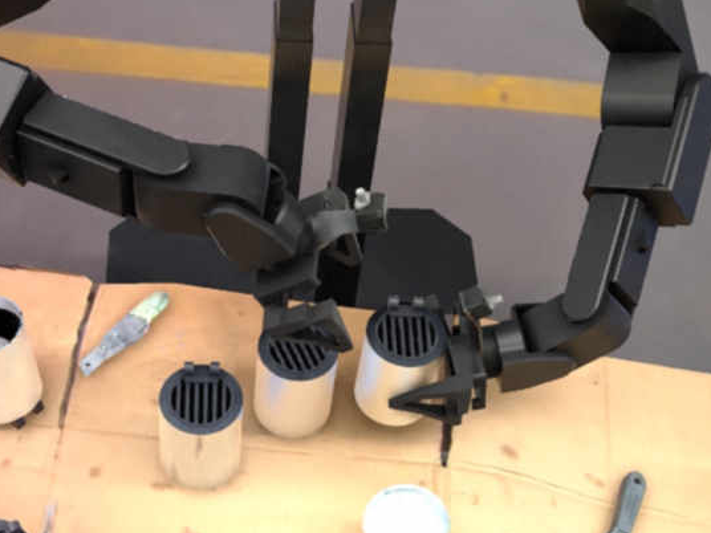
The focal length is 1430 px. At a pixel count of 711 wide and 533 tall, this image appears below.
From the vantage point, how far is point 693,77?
5.064 feet

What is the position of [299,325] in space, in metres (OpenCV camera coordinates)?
(-0.049, 0.052, 1.252)

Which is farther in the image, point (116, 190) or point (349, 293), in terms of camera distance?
point (349, 293)

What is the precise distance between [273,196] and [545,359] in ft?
1.283

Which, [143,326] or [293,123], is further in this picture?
[293,123]

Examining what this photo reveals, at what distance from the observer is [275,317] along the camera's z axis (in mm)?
1263

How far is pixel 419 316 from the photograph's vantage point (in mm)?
1481

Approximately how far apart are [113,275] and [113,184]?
3.615 feet

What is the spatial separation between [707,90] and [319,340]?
1.821 ft

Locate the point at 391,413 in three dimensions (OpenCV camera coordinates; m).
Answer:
(0.038, 0.154, 1.506)

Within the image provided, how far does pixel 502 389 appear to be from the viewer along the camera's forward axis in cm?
151.2

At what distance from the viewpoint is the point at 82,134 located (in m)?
1.210

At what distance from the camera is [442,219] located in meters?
2.441

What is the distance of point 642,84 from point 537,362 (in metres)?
0.330

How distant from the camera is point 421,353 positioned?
1.453 metres

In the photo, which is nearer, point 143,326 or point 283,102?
point 143,326

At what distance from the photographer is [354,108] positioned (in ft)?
5.840
